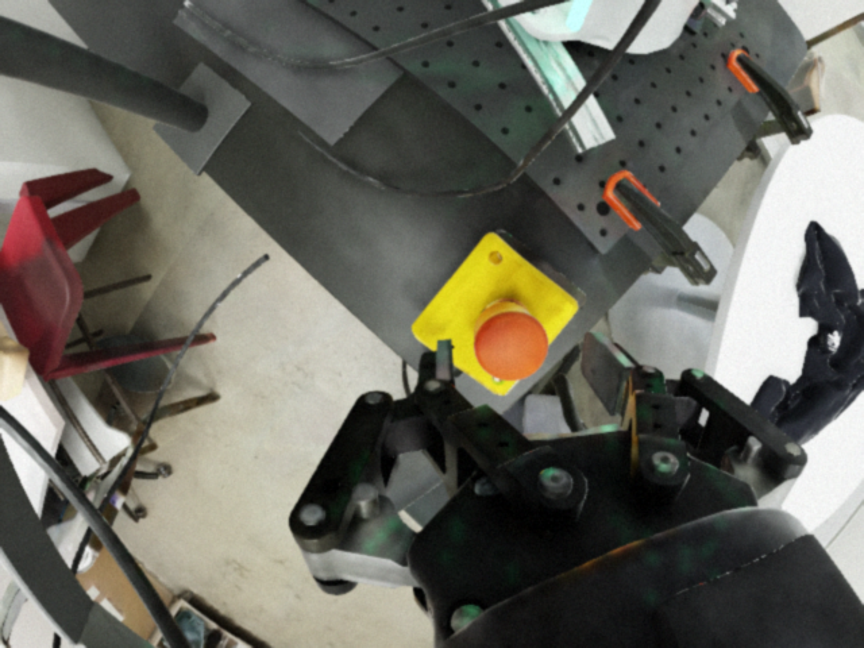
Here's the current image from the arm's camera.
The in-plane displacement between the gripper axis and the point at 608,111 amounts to 9.2 cm to the right and 13.7 cm up.
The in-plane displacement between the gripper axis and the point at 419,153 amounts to 4.9 cm to the left and 9.5 cm up.
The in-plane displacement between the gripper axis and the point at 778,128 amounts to 29.7 cm to the right and 16.9 cm up.
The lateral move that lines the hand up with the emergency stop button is 0.2 cm to the left.
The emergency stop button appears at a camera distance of 17.8 cm.
